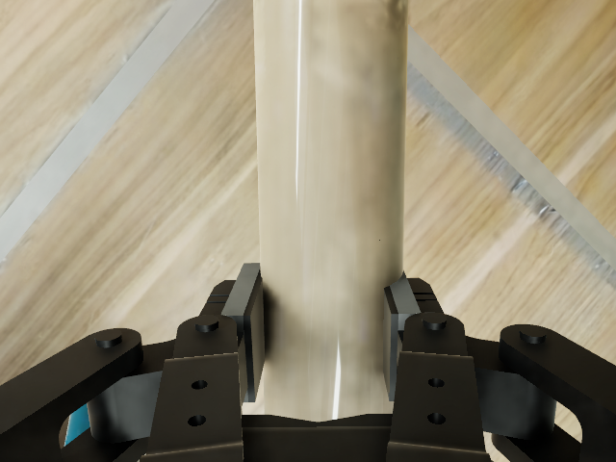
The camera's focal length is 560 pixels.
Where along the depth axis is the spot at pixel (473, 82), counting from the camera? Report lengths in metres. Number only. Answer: 0.37
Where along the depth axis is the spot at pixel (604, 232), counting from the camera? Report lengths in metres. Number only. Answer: 0.40
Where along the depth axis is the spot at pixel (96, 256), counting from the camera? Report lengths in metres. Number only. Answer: 0.36
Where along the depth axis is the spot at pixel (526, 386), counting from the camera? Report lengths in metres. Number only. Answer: 0.10
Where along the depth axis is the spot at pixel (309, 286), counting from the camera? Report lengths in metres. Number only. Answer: 0.13
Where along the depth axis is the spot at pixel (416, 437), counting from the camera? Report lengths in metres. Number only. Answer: 0.07
